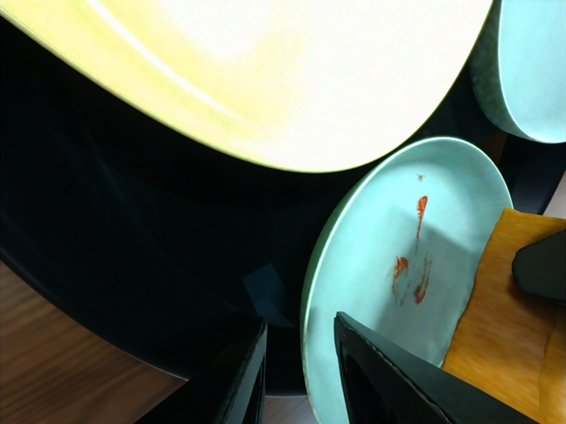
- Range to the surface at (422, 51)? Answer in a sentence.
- Measured from the camera, the surface at (422, 51) is 3.5 inches away.
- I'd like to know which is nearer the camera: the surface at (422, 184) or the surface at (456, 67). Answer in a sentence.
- Between the surface at (422, 184) and the surface at (456, 67), the lens is nearest to the surface at (456, 67).
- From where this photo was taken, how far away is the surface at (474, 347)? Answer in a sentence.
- The camera sees the surface at (474, 347) at a depth of 2.5 inches.
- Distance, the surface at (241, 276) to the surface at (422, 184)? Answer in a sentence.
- The actual distance between the surface at (241, 276) and the surface at (422, 184) is close to 5.2 inches.
